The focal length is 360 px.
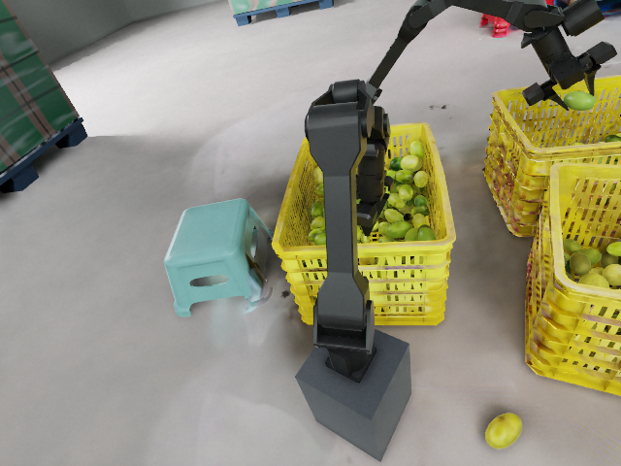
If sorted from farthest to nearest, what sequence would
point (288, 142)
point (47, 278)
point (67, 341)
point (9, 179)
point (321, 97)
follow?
point (9, 179) > point (288, 142) > point (47, 278) > point (67, 341) > point (321, 97)

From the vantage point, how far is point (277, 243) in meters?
0.726

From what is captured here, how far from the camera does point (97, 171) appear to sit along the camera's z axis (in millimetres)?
1846

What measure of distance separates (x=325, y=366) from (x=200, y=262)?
452mm

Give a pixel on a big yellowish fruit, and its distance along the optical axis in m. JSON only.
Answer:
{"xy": [503, 438], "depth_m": 0.600}

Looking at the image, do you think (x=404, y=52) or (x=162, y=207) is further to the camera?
(x=404, y=52)

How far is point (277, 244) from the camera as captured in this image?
2.376 feet

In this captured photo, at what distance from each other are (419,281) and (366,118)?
38.6 cm

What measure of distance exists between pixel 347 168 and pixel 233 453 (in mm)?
601

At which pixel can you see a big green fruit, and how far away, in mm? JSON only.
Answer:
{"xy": [402, 229], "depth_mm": 962}

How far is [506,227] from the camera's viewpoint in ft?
3.272

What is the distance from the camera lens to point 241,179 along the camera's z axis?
1.491 meters

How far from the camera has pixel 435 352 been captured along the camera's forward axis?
0.773m

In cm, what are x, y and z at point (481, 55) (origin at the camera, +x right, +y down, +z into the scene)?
(92.9, -96.0, 195.2)

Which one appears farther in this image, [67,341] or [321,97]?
[67,341]

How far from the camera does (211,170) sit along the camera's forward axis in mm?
1602

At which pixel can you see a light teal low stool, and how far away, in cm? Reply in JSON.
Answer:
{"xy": [232, 224], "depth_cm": 96.4}

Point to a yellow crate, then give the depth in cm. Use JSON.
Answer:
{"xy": [526, 195], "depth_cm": 87.6}

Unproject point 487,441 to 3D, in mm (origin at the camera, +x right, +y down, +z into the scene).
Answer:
(302, 354, 613)

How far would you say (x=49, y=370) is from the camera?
95.0 cm

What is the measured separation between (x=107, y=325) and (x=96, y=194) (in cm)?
86.4
